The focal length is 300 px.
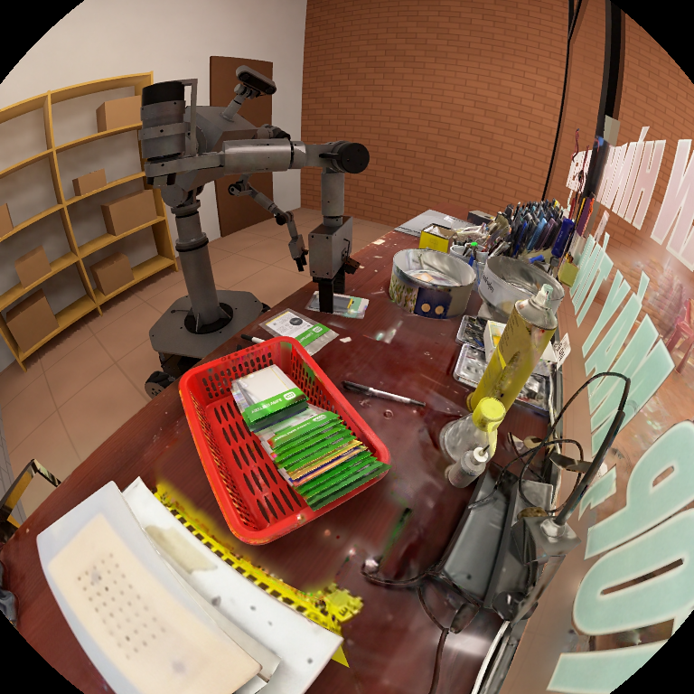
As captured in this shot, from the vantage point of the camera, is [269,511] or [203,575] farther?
[269,511]

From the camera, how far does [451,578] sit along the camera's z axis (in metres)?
0.24

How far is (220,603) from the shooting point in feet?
0.55

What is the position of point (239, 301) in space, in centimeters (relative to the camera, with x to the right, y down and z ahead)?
(-55.0, -23.2, 144.9)

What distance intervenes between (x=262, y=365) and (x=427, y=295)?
375 mm

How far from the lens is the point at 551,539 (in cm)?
20.2

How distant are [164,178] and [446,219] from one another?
2.833 feet

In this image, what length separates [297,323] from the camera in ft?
2.01

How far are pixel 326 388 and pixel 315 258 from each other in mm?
241

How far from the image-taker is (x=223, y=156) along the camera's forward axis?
1.077 feet

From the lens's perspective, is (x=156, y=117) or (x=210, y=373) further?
(x=210, y=373)

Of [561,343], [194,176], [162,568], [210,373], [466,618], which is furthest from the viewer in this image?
[194,176]

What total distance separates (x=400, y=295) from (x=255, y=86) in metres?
0.82

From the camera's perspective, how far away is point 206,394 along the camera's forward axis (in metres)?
0.43

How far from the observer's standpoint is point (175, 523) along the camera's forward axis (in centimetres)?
21.5

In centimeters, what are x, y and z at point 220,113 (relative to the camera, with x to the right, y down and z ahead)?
(-42.0, -77.2, 71.7)

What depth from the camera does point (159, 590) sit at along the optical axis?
0.13 m
